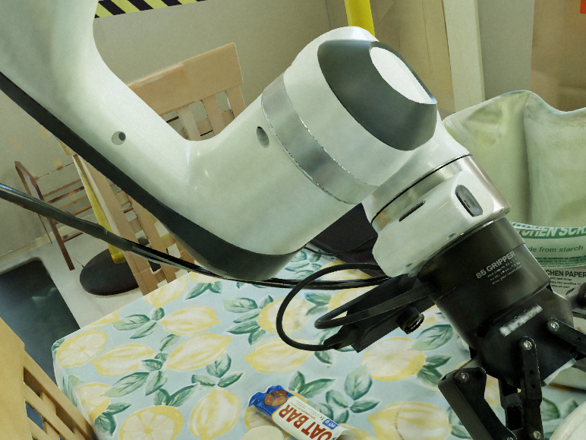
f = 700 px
Please report the distance between the lens and the surface at (263, 205).
A. 1.771 m
B. 0.430 m
C. 0.690 m
D. 1.105 m
B
Please report the distance between the lens and the snack bar seen at (306, 426).
A. 0.755 m
B. 1.445 m
A
Please report the distance between the lens and the surface at (218, 119).
A. 1.506 m
B. 0.350 m
C. 3.123 m
D. 0.726 m
A
